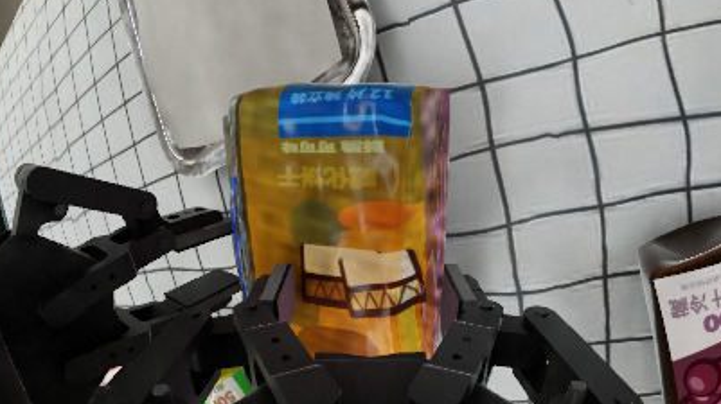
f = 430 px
- In the wrist camera image, what side-to-side and up-down translation aligns the tool tip with the white sheet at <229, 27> (m)? Return JSON. Count right and down as positive.
- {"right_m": -0.085, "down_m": -0.126}
- what sideways move puts the gripper in line with the spot at <349, 49> (m)? Return JSON. Positive means right.
- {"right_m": -0.008}
- How far is the white sheet beyond where the jaws currently end, along the gripper axis (m)? Return JSON.
- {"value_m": 0.108}
- The gripper needs to line up with the spot at <133, 70>; what side-to-side move does that take (m)? Return JSON. Count right as positive.
- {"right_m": -0.192}
- wrist view, how much up or down to line the jaws with the spot at <133, 70> (m)? Return JSON. Positive means down.
- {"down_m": -0.110}
- The spot at <349, 49> relative to the end effector axis, up/down, as seen from the wrist camera (m)? Return JSON. Use signs: + is down.
- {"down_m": -0.104}
- How far must I push the gripper forward so the fingertips line up with the spot at <349, 49> (m)? Return JSON.
- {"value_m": 0.074}
